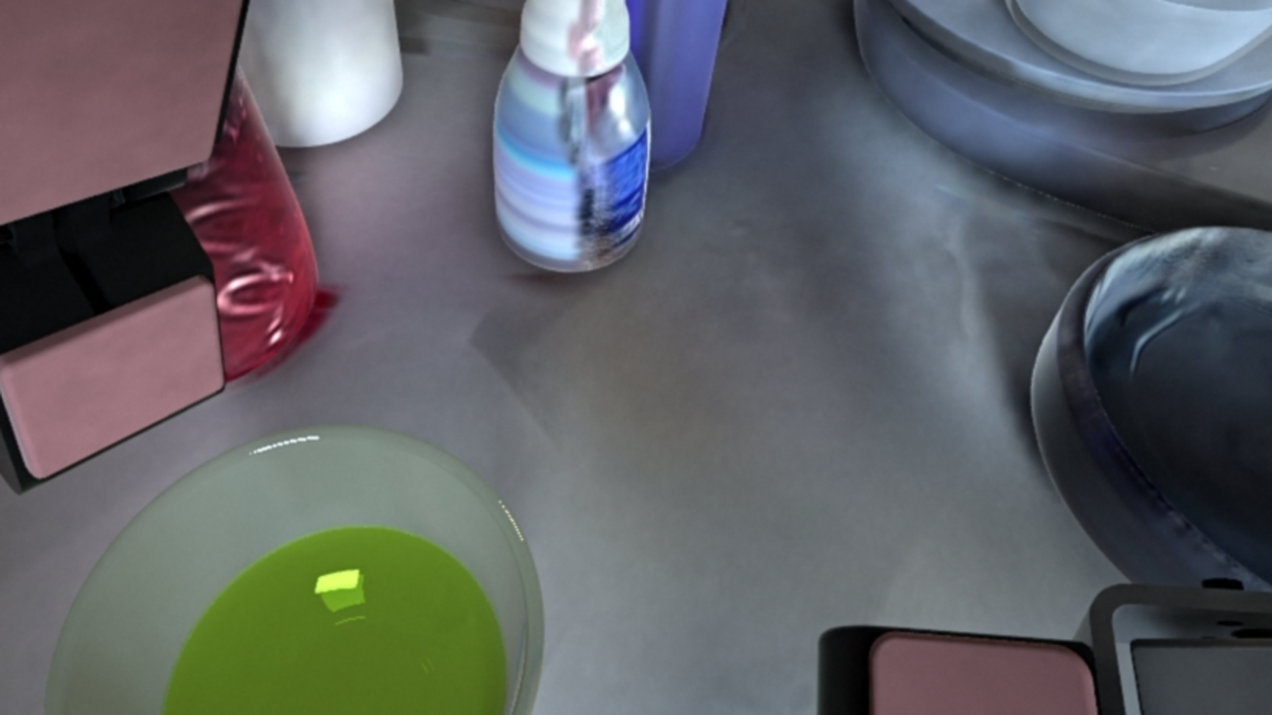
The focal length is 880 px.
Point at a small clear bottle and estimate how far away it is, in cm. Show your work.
Position in the image: (579, 206)
Opposite edges: (493, 154), (647, 163)
Apparent size = √((647 - 493)² + (163 - 154)²) = 154 px
Real size ≈ 3.8 cm
Depth = focal length · real size / apparent size = 880 · 3.8 / 154 = 21.7 cm
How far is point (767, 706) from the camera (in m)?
0.168
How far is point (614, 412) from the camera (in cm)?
20.5
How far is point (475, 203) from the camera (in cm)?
24.4
